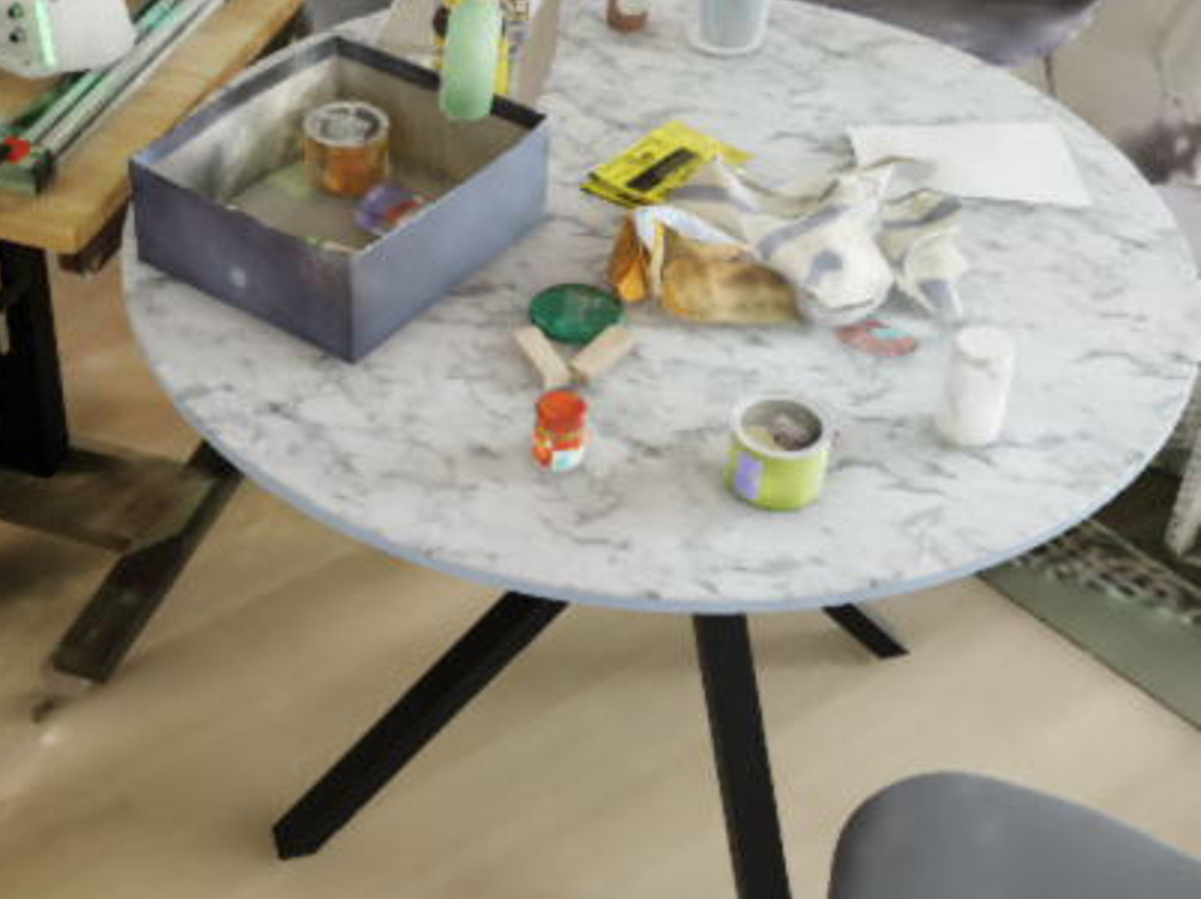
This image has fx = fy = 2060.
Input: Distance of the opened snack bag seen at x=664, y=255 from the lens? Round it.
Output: around 1.9 metres
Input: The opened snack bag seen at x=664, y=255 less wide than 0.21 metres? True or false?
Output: true
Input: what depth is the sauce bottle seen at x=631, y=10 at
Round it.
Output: around 2.3 metres
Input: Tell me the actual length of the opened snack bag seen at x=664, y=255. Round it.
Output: around 0.2 metres
